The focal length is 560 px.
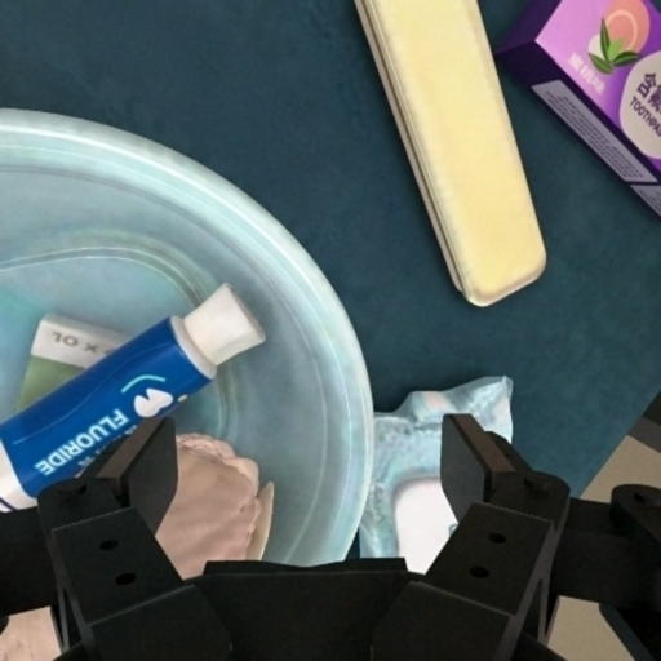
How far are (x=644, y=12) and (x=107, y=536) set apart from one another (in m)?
0.329

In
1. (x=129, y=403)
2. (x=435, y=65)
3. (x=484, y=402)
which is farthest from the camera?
(x=484, y=402)

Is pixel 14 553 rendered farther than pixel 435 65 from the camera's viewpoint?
No

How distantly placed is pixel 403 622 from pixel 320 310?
0.156m

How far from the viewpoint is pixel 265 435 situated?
0.980 feet

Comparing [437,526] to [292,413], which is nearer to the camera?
[292,413]

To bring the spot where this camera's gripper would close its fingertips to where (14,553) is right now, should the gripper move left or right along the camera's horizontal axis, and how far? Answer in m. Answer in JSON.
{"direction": "left", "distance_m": 0.049}

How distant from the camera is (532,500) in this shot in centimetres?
10.2

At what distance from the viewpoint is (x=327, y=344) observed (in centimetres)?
21.7

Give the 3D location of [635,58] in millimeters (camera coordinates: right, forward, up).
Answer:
(153, 282, 137)

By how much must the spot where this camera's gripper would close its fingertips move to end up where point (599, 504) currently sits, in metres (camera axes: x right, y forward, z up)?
(0.058, -0.044, -0.002)

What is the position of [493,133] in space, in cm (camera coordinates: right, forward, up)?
(8.4, 28.8, 10.1)

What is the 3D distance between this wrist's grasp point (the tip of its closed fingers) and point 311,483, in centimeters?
11.0

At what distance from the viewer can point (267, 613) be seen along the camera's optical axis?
0.075 meters

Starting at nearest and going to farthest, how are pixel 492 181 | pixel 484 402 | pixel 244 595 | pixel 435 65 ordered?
1. pixel 244 595
2. pixel 435 65
3. pixel 492 181
4. pixel 484 402

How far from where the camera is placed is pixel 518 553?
0.078m

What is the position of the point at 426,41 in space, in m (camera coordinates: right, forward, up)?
(0.046, 0.267, 0.137)

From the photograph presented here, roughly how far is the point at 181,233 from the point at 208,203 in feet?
0.232

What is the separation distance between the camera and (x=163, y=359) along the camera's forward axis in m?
0.233

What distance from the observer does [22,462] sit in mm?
233

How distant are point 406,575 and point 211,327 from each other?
0.170m

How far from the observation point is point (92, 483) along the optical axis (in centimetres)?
10.8

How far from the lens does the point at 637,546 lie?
0.095 meters

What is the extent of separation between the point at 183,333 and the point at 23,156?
90 mm

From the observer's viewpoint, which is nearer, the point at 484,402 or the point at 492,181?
the point at 492,181

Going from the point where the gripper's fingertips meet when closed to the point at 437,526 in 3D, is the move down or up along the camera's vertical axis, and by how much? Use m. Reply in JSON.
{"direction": "down", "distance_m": 0.073}
